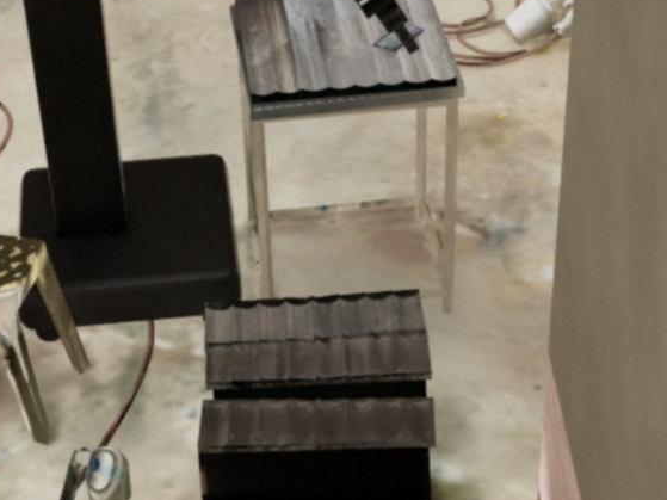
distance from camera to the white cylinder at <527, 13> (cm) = 543
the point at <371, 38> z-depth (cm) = 413
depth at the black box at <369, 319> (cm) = 375
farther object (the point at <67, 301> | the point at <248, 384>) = point at <67, 301>
